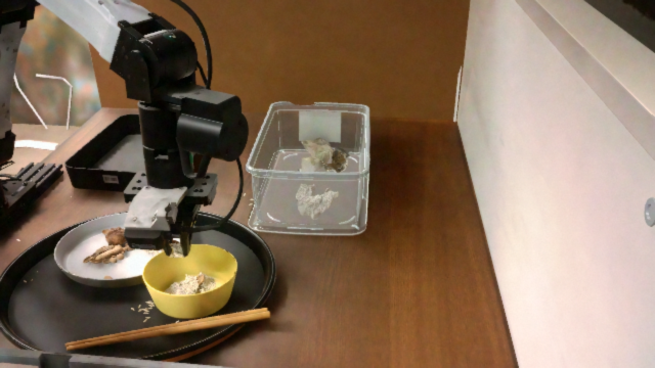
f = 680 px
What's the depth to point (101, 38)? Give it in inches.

~29 inches

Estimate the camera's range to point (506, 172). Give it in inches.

~36 inches

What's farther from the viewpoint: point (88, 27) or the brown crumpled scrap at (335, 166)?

the brown crumpled scrap at (335, 166)

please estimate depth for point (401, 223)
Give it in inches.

~43 inches

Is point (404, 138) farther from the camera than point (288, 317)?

yes

